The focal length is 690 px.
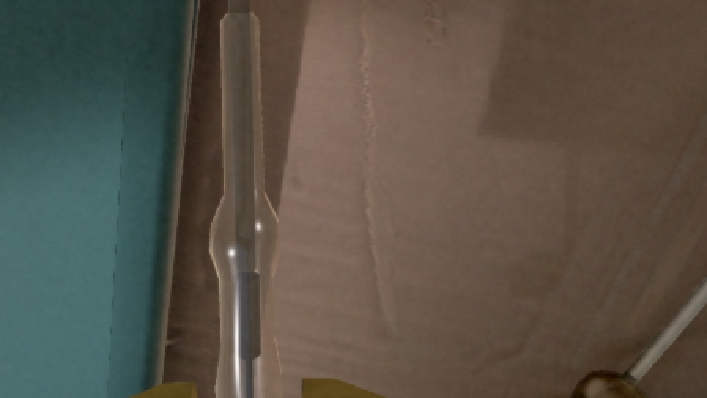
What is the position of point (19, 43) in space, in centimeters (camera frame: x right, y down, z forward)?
(-5.6, -2.6, 10.7)

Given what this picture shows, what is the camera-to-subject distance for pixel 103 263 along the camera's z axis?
0.400 ft

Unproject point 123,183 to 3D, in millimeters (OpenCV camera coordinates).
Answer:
(-42, -3, 118)

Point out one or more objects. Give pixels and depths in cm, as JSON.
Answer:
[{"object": "clear screwdriver", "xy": [248, 271], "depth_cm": 8.3}]

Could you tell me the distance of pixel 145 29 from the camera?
0.359 ft

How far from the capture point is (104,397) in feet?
0.433

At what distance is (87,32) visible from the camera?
108mm

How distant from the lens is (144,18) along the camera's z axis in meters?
0.109

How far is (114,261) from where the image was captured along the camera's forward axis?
0.401ft

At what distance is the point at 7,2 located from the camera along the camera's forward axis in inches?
4.11

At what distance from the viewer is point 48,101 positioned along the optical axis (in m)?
0.111
